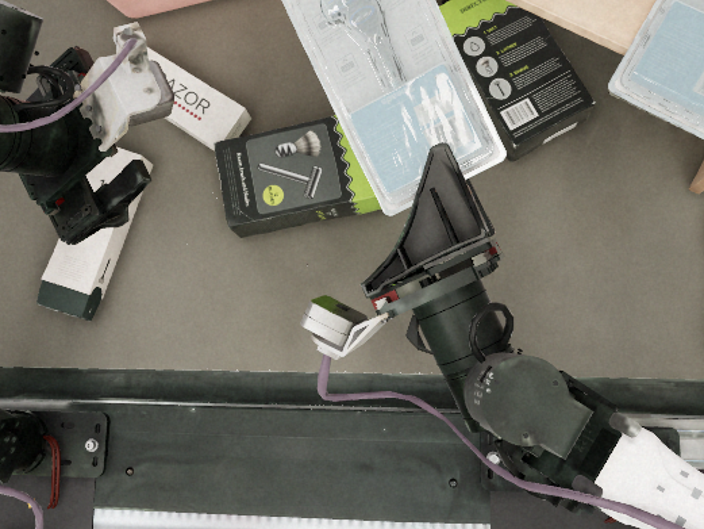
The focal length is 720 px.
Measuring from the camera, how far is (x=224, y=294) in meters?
0.815

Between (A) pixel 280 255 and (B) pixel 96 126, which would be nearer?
(B) pixel 96 126

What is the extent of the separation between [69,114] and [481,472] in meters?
0.521

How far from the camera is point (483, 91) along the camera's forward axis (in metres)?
0.770

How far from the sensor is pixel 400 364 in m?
0.780

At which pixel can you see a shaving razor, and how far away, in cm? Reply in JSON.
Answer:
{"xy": [420, 102], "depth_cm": 53.6}

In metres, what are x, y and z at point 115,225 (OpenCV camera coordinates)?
(-0.227, -0.038, 0.689)

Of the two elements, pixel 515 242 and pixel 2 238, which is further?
pixel 2 238

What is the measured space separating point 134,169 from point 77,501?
410 millimetres

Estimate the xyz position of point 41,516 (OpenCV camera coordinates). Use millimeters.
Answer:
(-306, 247, 701)

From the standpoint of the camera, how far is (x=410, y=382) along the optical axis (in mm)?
787

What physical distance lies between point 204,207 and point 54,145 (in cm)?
27.9

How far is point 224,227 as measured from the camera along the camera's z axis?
32.61 inches

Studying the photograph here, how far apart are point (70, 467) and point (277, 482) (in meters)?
0.231

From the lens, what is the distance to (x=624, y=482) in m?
0.491

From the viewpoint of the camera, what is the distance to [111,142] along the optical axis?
0.574 m

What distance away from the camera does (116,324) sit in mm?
822

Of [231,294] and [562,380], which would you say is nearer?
[562,380]
